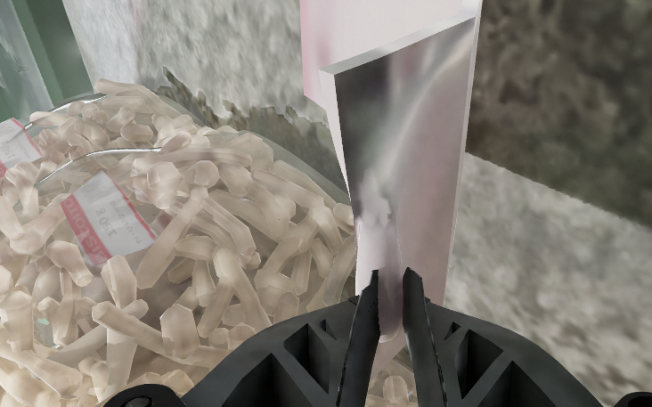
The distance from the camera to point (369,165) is 4.4 inches.
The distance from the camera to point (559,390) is 2.7 inches.
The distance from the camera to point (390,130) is 4.5 inches.
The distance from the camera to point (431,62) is 4.8 inches.
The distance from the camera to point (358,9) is 10.0 inches.
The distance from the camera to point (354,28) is 10.3 inches.
